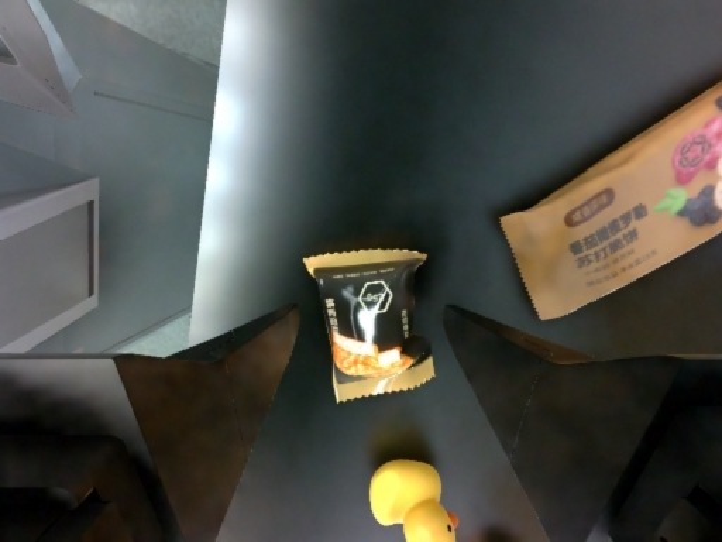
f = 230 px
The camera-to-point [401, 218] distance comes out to 11 cm.
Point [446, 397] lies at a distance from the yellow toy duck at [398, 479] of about 6 cm.
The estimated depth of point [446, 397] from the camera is 14 cm.
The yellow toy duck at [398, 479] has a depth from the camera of 14 cm.
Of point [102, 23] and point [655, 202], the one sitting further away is point [102, 23].
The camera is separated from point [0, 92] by 15 cm.
